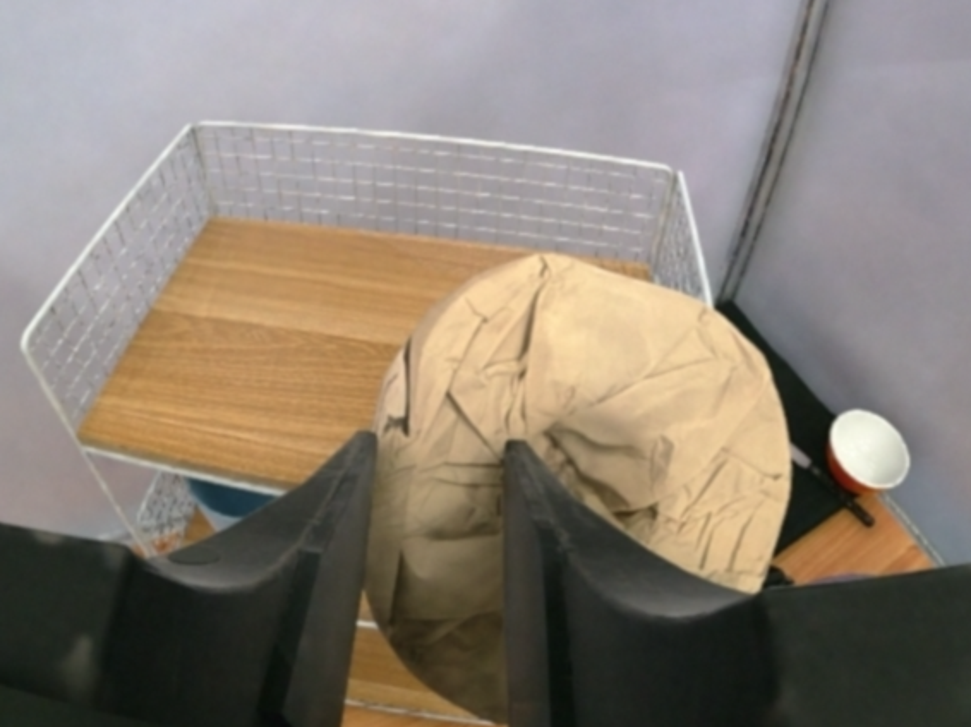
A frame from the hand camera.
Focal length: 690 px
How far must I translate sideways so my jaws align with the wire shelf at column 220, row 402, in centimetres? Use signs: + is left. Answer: 11.0
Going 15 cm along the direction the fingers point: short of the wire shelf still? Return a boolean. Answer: False
